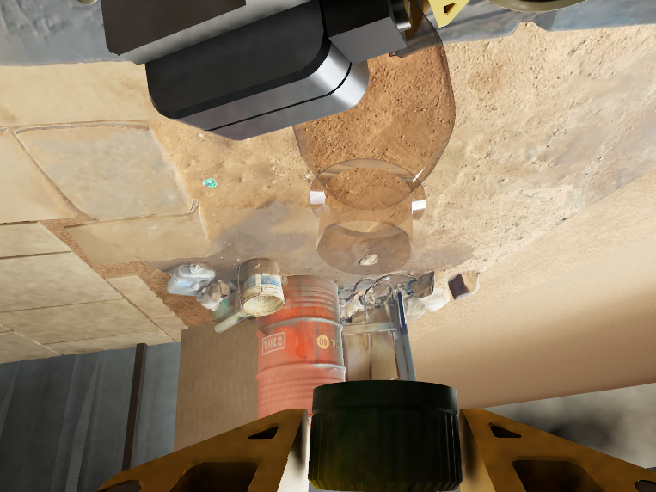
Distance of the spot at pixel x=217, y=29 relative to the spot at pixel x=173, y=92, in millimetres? 17mm.
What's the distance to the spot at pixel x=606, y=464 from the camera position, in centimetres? 6.4cm.
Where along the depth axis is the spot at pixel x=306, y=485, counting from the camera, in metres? 0.091m.
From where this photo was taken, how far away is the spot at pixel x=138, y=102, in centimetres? 154.9cm.
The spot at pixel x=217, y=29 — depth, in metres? 0.082m.
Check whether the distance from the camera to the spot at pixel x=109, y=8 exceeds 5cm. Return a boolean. True
